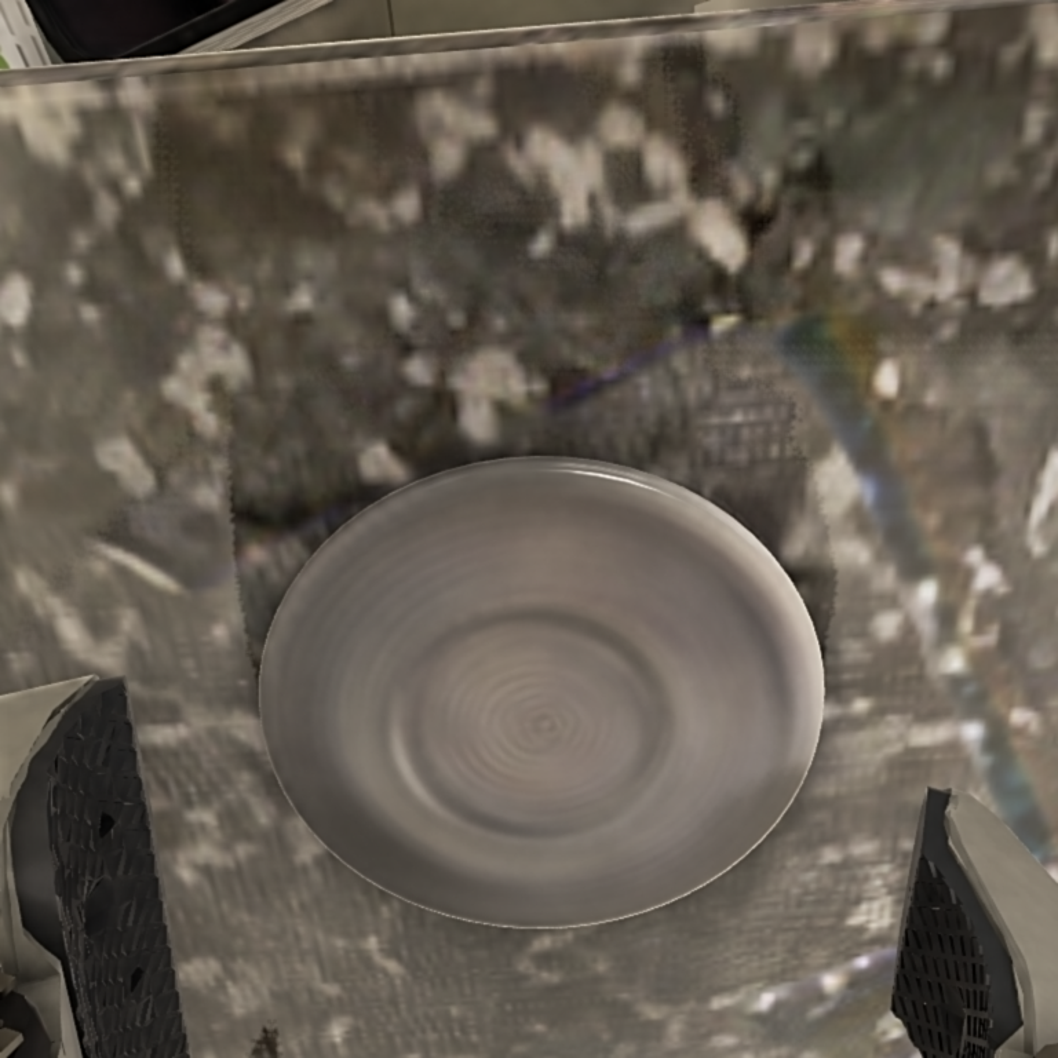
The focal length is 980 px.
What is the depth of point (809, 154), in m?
0.104
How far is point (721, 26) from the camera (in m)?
0.099
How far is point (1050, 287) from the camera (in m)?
0.110
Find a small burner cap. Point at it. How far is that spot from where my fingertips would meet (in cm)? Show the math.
Where the fingertips would meet: at (535, 797), depth ≈ 12.2 cm
Small burner cap: at (582, 711), depth ≈ 13.0 cm
Ahead = object depth - fingertip depth = 13.0 - 12.2 = 0.8 cm
Right of the fingertips ≈ 0.6 cm
Down from the fingertips ≈ -0.9 cm
Straight-line distance = √(ahead² + right² + down²) = √(0.8² + 0.6² + (-0.9)²) = 1.3 cm
